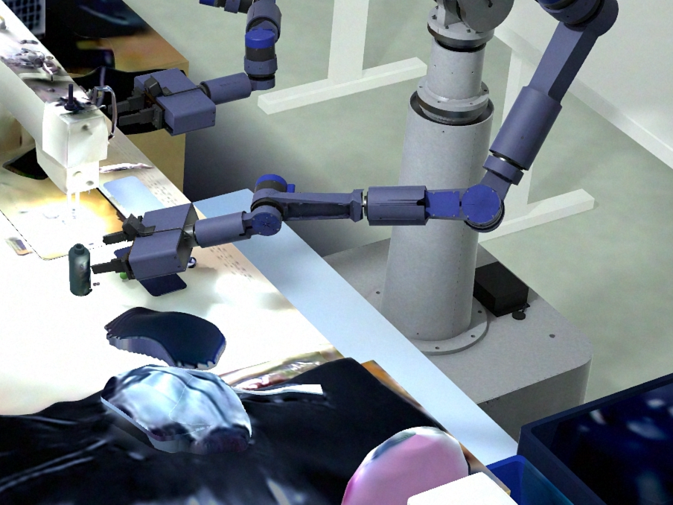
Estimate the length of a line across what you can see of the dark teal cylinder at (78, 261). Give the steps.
True span ≈ 9.1 cm
Edges: (77, 243), (81, 296)
Span in the image = sqrt((81 - 77)^2 + (296 - 243)^2) = 53 px
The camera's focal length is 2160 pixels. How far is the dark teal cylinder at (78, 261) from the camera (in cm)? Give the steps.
Depth = focal length * true span / span in the image = 2160 * 9.1 / 53 = 370.9 cm
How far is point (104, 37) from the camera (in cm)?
463.5
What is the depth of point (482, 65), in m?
4.002
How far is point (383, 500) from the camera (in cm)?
291.1
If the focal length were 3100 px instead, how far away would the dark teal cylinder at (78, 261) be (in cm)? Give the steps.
Depth = focal length * true span / span in the image = 3100 * 9.1 / 53 = 532.3 cm
